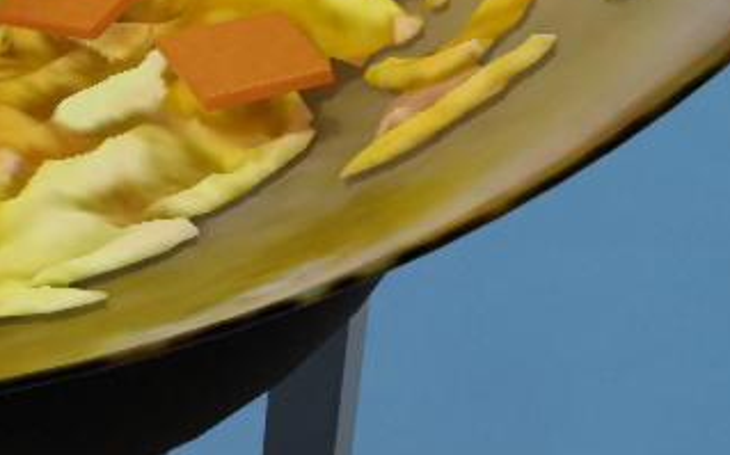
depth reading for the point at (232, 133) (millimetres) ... 1007
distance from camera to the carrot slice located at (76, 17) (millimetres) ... 1036
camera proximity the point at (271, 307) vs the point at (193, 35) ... point at (271, 307)
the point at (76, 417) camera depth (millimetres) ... 1015
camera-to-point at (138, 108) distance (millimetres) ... 1015
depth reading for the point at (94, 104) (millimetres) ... 1016
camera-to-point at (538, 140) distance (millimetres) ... 905
